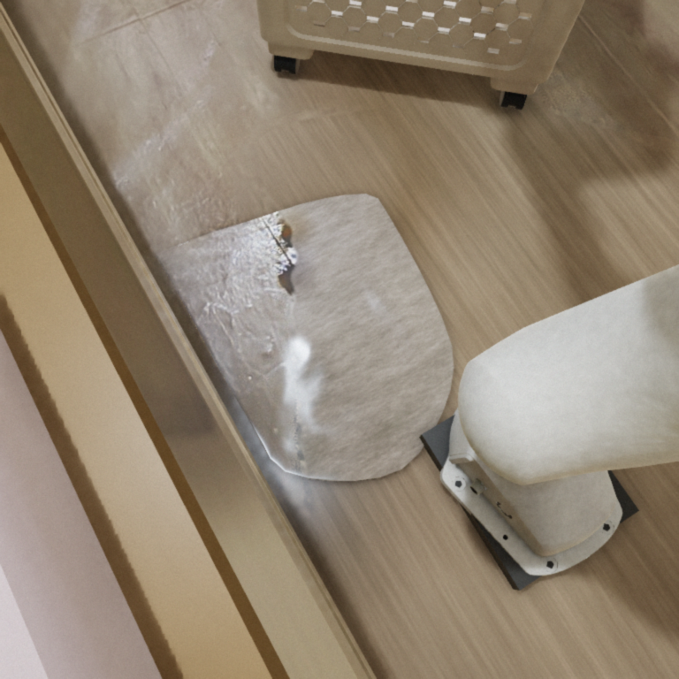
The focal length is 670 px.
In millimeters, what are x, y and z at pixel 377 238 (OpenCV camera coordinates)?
(51, -135, 892)

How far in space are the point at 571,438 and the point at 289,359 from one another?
0.468 metres

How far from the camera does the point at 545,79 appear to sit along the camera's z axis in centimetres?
89.8

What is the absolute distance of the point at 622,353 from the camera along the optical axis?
0.373m

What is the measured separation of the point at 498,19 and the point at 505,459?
0.604m

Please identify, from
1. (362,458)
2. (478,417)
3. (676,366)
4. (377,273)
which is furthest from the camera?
(377,273)

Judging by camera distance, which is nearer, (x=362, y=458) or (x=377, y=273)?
(x=362, y=458)

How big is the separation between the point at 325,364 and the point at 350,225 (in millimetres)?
199

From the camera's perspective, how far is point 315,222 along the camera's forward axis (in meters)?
0.897

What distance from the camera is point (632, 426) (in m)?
0.382

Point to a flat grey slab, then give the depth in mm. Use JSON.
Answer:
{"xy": [312, 296], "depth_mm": 857}

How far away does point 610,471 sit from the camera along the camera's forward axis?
2.582 feet

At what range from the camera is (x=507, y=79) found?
0.903 m

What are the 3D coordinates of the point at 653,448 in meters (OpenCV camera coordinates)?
(0.182, 0.063, 0.388)

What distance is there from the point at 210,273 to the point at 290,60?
13.06 inches

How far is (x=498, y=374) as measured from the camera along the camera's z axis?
438 mm

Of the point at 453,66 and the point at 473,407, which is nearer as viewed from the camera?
the point at 473,407

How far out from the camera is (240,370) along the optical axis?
841mm
